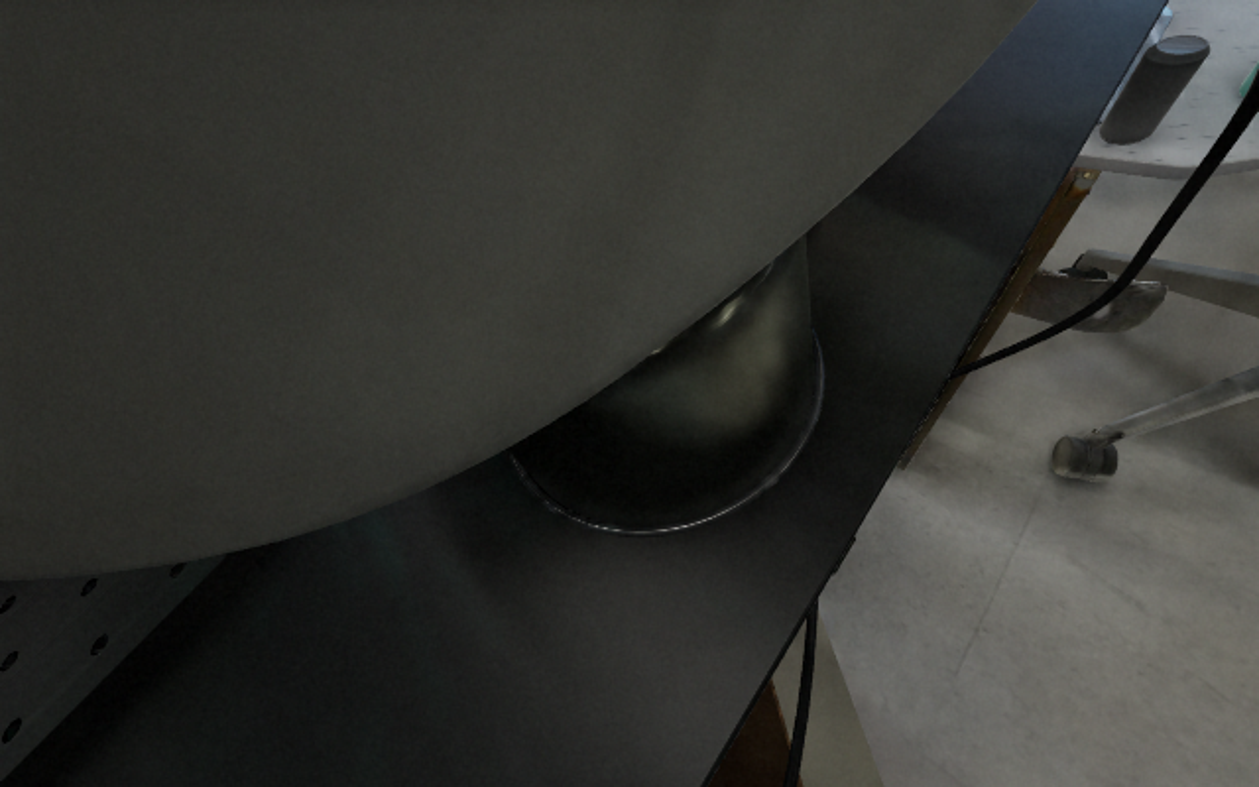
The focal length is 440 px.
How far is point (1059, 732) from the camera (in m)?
0.547
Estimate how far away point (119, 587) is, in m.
0.133
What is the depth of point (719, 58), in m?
0.037
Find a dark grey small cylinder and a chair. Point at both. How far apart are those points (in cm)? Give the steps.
Dark grey small cylinder: at (1126, 122), depth ≈ 28.8 cm
Chair: at (1084, 453), depth ≈ 64.2 cm
Gap in the image plane ≈ 43.1 cm
Depth gap = 64.2 - 28.8 = 35.4 cm
Straight-line distance = sqrt(gap in the image plane^2 + depth gap^2) = sqrt(43.1^2 + 35.4^2) = 55.8 cm
